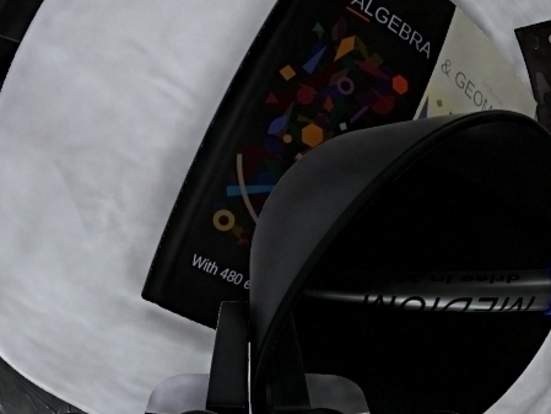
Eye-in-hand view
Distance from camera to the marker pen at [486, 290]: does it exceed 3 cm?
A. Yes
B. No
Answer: A. Yes
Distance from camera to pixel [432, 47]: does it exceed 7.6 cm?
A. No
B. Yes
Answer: B. Yes
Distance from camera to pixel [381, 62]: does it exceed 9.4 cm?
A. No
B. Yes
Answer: B. Yes
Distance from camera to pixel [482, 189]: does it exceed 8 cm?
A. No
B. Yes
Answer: B. Yes
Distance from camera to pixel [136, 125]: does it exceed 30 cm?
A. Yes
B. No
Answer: B. No
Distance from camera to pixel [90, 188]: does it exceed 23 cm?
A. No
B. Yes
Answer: A. No
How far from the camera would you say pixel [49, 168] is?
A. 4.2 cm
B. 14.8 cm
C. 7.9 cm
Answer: B. 14.8 cm
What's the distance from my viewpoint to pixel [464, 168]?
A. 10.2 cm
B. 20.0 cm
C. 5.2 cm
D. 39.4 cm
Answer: A. 10.2 cm
